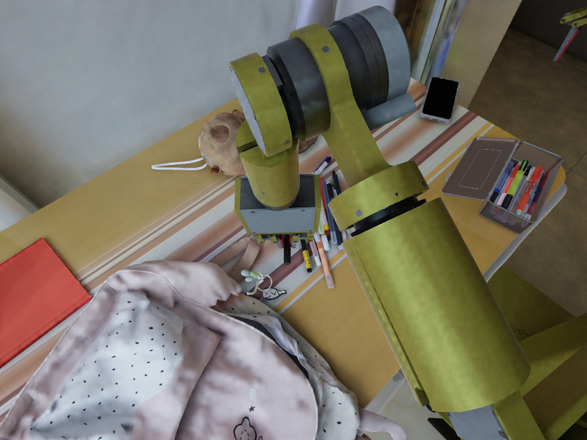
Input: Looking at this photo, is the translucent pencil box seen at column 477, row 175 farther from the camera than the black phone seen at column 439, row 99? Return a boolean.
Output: false
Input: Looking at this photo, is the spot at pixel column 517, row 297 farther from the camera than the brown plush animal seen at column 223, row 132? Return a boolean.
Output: true
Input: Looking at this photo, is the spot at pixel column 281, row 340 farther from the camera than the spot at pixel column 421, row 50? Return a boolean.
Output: false
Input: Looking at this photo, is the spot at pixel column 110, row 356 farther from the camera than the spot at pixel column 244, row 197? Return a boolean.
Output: true
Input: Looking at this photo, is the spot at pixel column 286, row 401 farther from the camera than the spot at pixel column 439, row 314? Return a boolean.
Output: true
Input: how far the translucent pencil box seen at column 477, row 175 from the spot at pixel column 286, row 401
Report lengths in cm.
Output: about 53.7 cm
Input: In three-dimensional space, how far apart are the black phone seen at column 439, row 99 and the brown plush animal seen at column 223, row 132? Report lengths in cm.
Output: about 51.8 cm
